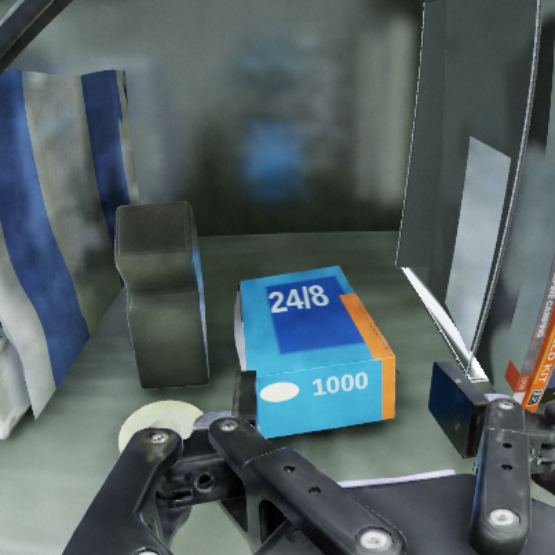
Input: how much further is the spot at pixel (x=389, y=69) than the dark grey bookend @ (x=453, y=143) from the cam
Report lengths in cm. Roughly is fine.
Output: 13 centimeters
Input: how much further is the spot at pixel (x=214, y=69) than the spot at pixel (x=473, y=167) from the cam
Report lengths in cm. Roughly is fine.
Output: 16 centimeters
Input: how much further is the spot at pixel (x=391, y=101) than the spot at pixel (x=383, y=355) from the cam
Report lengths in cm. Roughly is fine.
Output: 21 centimeters
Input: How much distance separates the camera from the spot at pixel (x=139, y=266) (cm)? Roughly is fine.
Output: 22 centimeters
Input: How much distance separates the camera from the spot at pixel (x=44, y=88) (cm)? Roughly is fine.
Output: 23 centimeters
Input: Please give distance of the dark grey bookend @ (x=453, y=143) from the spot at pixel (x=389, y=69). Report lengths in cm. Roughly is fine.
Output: 18 centimeters
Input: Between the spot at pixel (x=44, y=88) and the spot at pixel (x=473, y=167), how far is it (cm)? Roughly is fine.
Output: 26 centimeters
